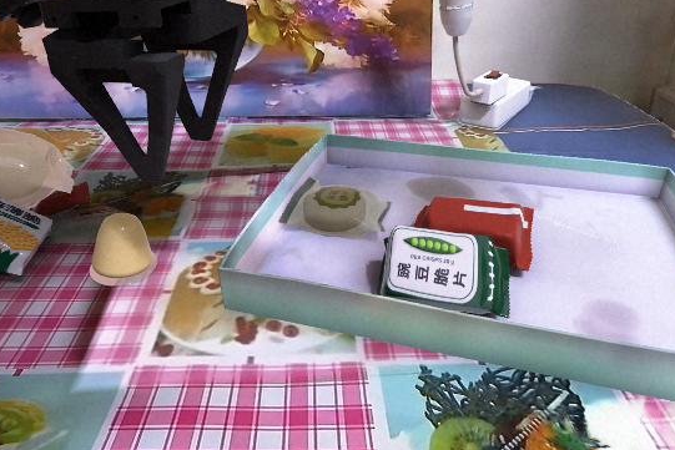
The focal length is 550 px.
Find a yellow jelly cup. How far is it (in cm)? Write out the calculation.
Location: (124, 262)
Endpoints: (123, 213), (123, 285)
Size in the image = 285 − 213 = 72 px
Physical size ≈ 4.8 cm
Distance from the camera = focal length × physical size ÷ size in the image = 550 × 4.8 ÷ 72 = 36.7 cm
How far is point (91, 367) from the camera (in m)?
0.299
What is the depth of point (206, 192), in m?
0.487
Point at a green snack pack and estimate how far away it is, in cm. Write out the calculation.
Location: (454, 282)
Endpoints: (382, 262), (508, 278)
Size in the image = √((508 − 382)² + (278 − 262)²) = 127 px
Physical size ≈ 7.5 cm
Distance from the camera = focal length × physical size ÷ size in the image = 550 × 7.5 ÷ 127 = 32.5 cm
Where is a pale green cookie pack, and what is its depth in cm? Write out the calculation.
Location: (310, 210)
Endpoints: (290, 200), (382, 220)
Size in the image = √((382 − 290)² + (220 − 200)²) = 94 px
Physical size ≈ 7.3 cm
Distance from the camera = focal length × physical size ÷ size in the image = 550 × 7.3 ÷ 94 = 42.7 cm
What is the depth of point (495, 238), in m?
0.357
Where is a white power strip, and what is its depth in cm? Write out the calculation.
Location: (495, 86)
Endpoints: (489, 128), (499, 72)
Size in the image = √((499 − 489)² + (128 − 72)²) = 57 px
Physical size ≈ 6.3 cm
Distance from the camera = focal length × physical size ÷ size in the image = 550 × 6.3 ÷ 57 = 60.8 cm
